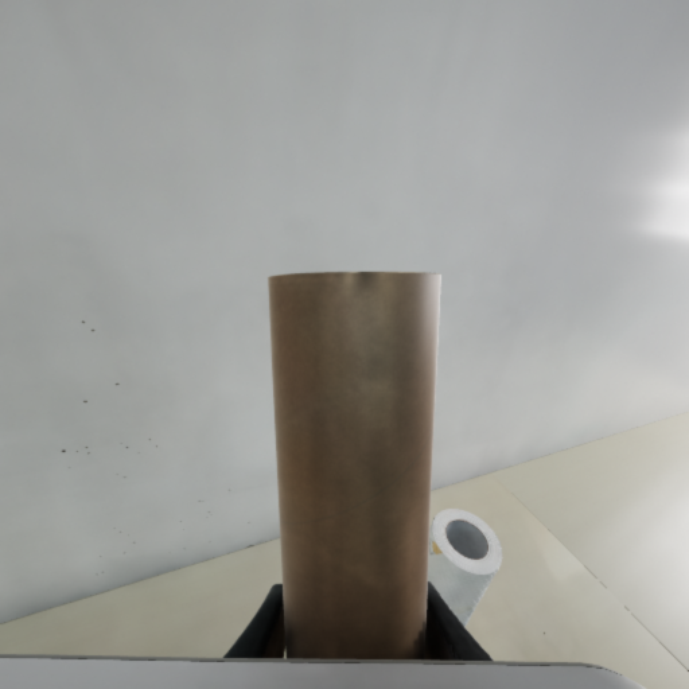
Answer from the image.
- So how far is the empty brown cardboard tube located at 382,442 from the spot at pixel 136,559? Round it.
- about 59 cm
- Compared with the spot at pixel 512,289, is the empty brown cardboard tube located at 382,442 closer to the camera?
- yes
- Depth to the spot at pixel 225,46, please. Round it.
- about 27 cm
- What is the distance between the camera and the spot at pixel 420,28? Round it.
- about 33 cm
